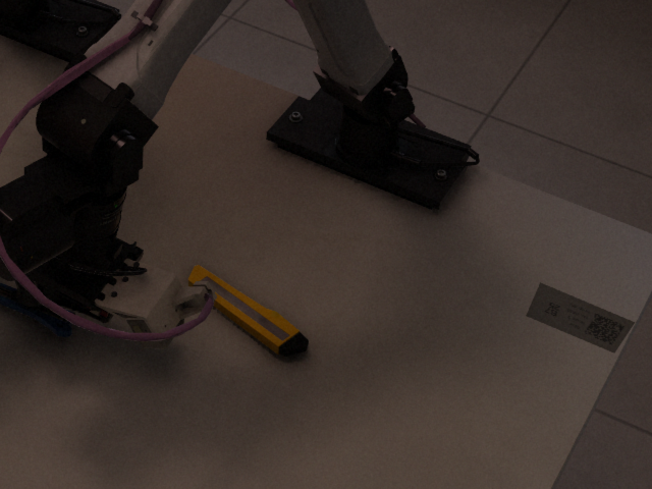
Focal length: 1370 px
### If I'm looking through this camera, how far away is the surface at (45, 169)? Reply in plain English.
Around 1.11m.

### What is the distance between the camera and the surface at (448, 218)? Reply in plain English.
Looks like 1.45m.

### Work out how far the yellow utility knife at (271, 334) is from the camera's viewpoint. Reply in plain English.
The depth is 1.29m.

### The surface at (324, 9) — depth? Reply in plain English.
Looks like 1.23m.

### Find the distance between the surface at (651, 419) and the camera. Reply in plain English.
The depth is 2.24m.

